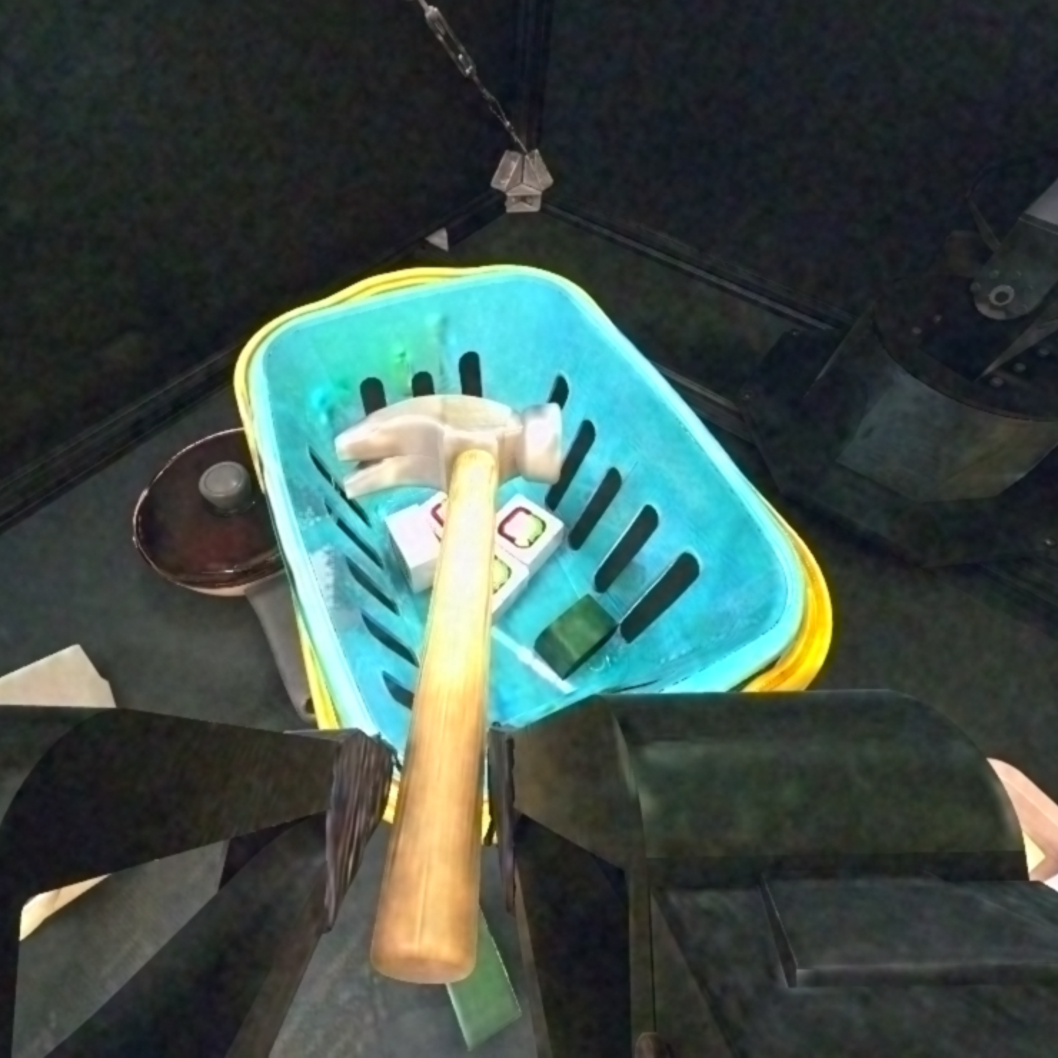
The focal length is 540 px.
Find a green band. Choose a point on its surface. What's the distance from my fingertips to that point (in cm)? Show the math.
Where the fingertips would meet: at (446, 761), depth ≈ 10.2 cm
Green band: at (591, 631), depth ≈ 29.0 cm
Forward = object depth - fingertip depth = 29.0 - 10.2 = 18.8 cm
Right of the fingertips ≈ 6.3 cm
Down from the fingertips ≈ 1.8 cm
Distance = √(forward² + right² + down²) = √(18.8² + 6.3² + 1.8²) = 19.9 cm
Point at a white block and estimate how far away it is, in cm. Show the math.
Position in the image: (513, 525)
Edges: (503, 507), (550, 554)
Apparent size = √((550 - 503)² + (554 - 507)²) = 66 px
Physical size ≈ 4.1 cm
Depth = focal length · physical size / apparent size = 540 · 4.1 / 66 = 33.5 cm
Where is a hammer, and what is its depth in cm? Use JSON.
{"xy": [445, 443], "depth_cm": 16.8}
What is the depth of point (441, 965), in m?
0.072
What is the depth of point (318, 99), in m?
0.384
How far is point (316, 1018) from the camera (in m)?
0.225
